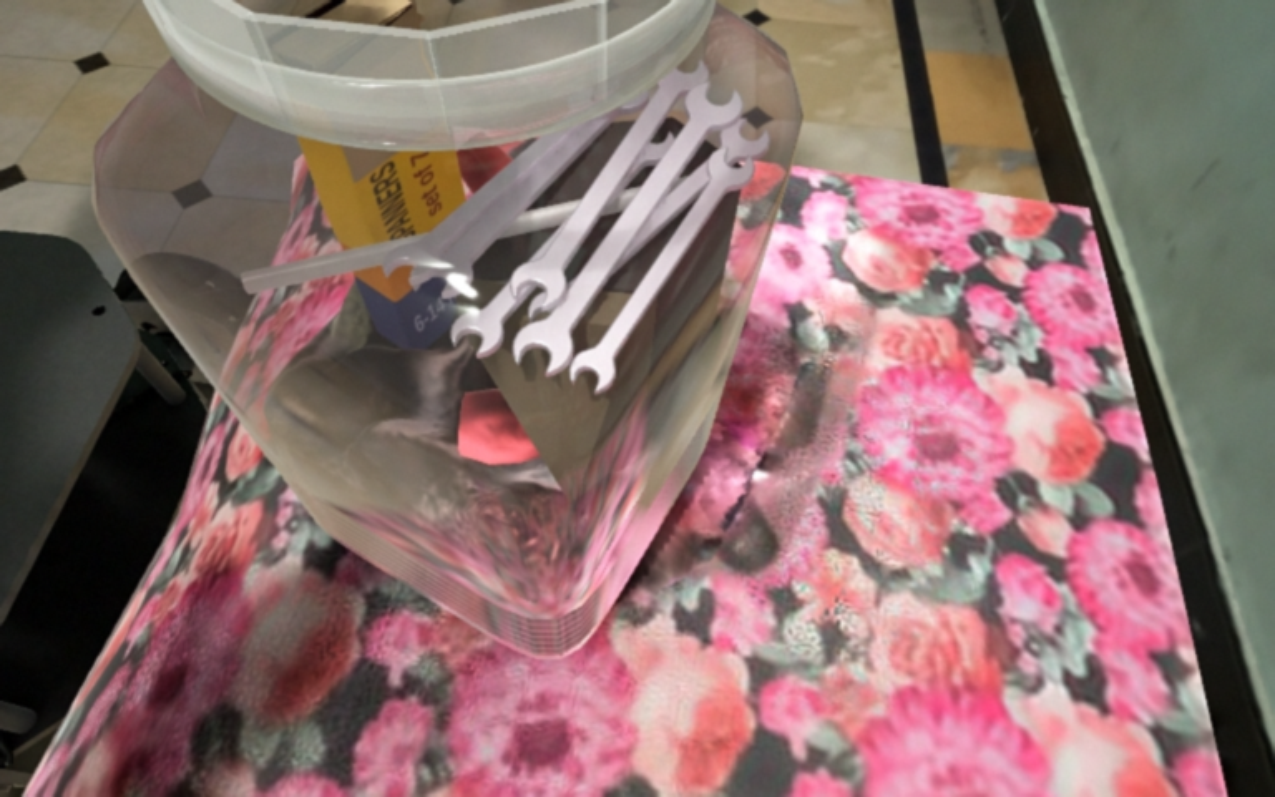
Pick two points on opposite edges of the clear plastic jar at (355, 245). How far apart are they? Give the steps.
Real size ≈ 16.5 cm
Endpoints: (93, 165), (732, 362)
Size in the image = √((732 − 93)² + (362 − 165)²) = 669 px
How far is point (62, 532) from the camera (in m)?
0.784
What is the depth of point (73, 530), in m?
0.785
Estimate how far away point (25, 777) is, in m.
0.727
